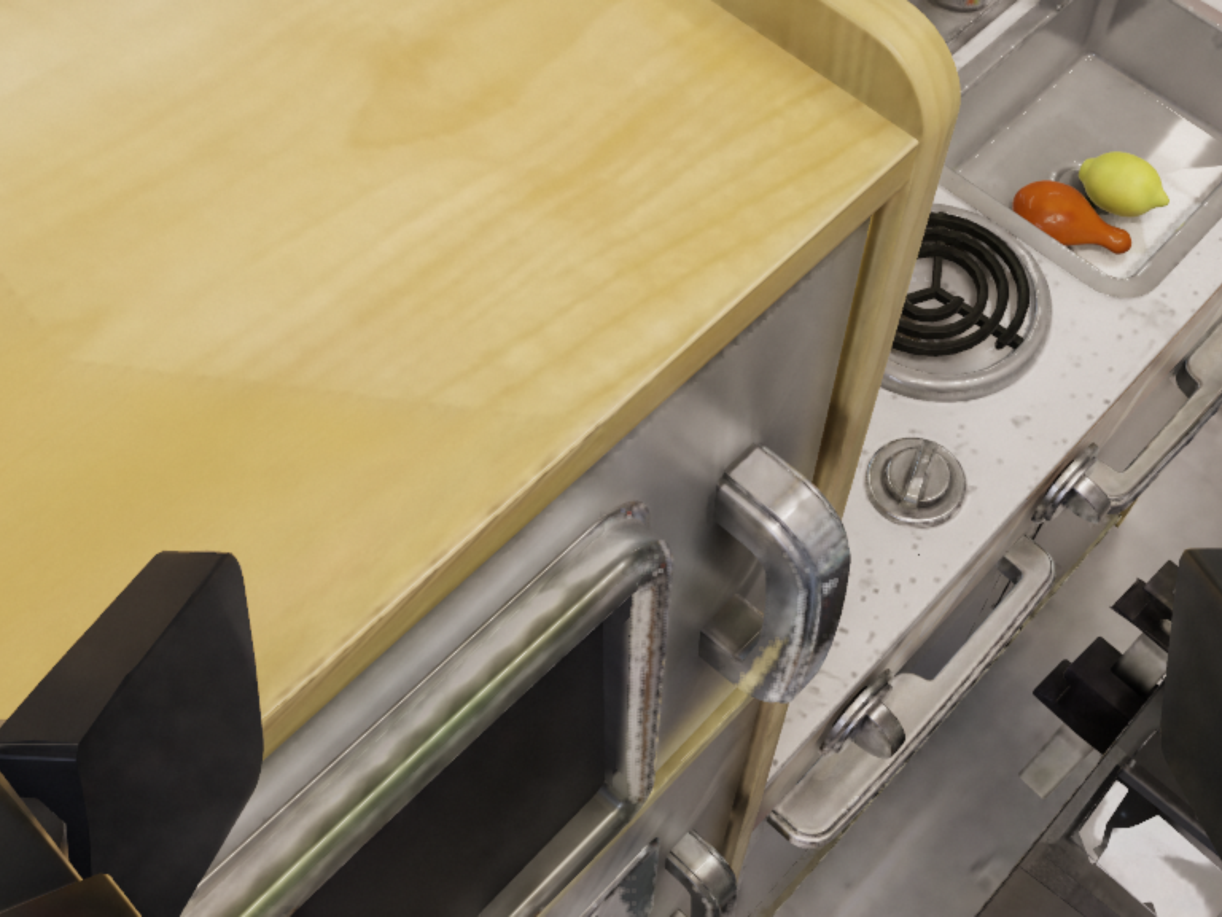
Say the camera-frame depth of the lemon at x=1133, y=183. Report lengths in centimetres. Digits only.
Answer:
91.4
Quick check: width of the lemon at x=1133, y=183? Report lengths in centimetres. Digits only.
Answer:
4.4
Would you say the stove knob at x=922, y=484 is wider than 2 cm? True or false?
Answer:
true
